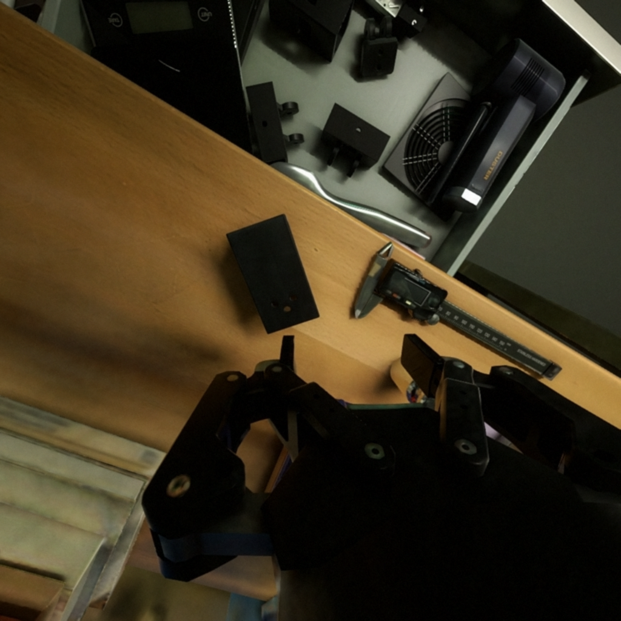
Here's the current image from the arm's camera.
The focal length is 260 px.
Out of the caliper located at 414,288 and pixel 547,177, which one is the farther away? Reply in plain English.
=> Between the caliper located at 414,288 and pixel 547,177, the object deeper in the scene is pixel 547,177.
What's the depth to the black bracket located at 342,124? Reply in plain English.
=> The camera sees the black bracket located at 342,124 at a depth of 30.7 cm.
From the camera's viewpoint, is the white book located at 74,498 closer in than pixel 306,65? Answer yes or no.
=> Yes
Is pixel 282,589 in excess of 2 cm from the lens? Answer yes or no.
=> Yes
Q: distance between the black bracket located at 342,124 and the white book located at 74,498? Reply in plain English.
=> The distance separating the black bracket located at 342,124 and the white book located at 74,498 is roughly 46.2 cm.
